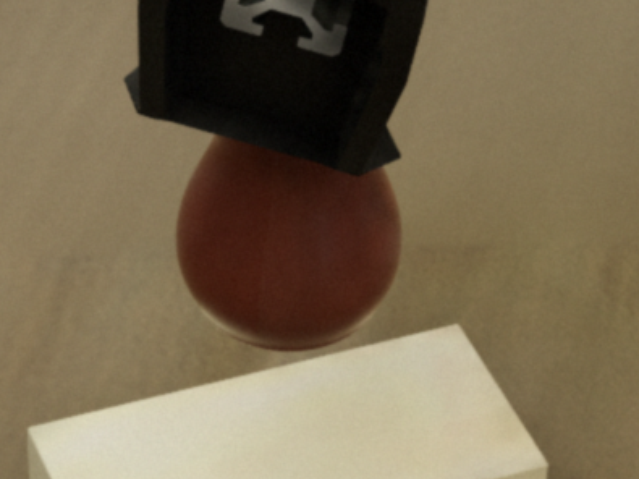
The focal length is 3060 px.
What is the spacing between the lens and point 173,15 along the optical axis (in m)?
0.295

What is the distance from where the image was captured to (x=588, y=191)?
483 millimetres

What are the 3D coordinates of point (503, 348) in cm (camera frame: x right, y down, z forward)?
(2.7, 1.6, 45.4)

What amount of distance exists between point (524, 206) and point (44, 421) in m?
0.088

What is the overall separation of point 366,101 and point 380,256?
0.154 feet

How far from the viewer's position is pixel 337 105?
306mm

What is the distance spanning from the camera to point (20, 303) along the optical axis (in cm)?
45.8

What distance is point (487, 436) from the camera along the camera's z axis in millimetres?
396

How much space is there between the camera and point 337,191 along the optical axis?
332 millimetres

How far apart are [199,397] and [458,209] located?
0.297 feet

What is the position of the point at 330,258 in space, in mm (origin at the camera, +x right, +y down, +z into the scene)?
(1, 2, 335)

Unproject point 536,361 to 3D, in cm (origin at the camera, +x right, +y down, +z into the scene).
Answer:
(3.2, 1.8, 45.2)

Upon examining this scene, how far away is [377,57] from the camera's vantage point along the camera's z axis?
0.971ft

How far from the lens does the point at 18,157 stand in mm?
485

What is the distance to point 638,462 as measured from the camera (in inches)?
17.15

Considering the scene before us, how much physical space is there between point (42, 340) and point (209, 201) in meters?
0.121
